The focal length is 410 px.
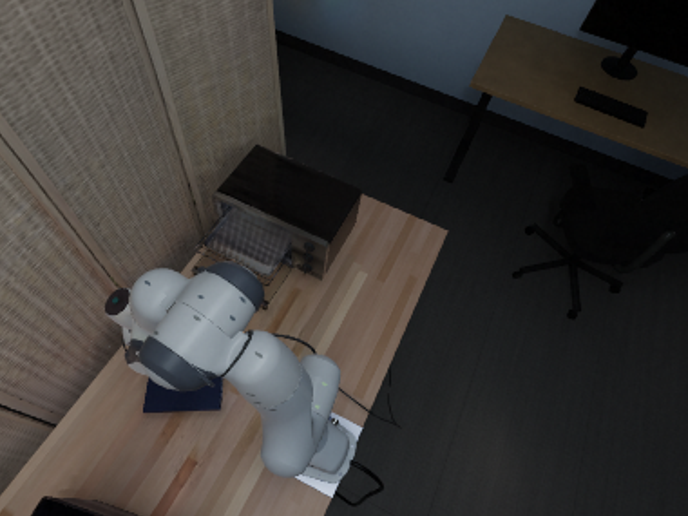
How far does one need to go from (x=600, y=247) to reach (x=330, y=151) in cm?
172.1

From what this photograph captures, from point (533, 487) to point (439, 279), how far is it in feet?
3.71

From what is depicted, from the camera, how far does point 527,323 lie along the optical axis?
2.29 meters

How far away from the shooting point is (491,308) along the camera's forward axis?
2.32m

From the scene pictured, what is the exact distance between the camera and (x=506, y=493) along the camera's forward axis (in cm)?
180.7

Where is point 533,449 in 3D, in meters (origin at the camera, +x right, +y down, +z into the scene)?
(0.908, 0.928, 1.923)

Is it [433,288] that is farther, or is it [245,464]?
[433,288]

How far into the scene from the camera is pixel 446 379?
207.2 centimetres

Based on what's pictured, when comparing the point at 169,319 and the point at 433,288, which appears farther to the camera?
the point at 433,288

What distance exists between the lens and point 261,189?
1327 millimetres

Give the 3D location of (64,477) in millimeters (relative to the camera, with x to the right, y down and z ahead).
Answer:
(-732, 575, 1030)

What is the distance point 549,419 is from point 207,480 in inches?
66.97

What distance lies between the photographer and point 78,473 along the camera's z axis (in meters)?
1.04

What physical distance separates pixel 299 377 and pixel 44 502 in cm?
64.4

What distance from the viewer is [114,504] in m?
1.01

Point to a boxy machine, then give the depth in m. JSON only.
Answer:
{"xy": [286, 219], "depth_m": 1.272}

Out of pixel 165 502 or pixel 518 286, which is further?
pixel 518 286

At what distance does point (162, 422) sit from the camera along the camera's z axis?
1.12 metres
